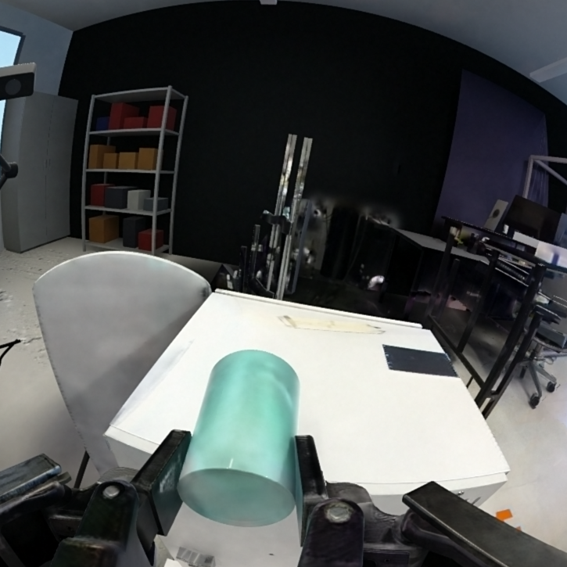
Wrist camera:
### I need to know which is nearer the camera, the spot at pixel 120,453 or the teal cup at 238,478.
The teal cup at 238,478

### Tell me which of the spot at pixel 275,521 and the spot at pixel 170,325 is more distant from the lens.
The spot at pixel 170,325

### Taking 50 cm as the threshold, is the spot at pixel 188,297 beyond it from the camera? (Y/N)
N

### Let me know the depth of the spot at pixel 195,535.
19.5 cm

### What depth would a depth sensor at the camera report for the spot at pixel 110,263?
30.4 cm

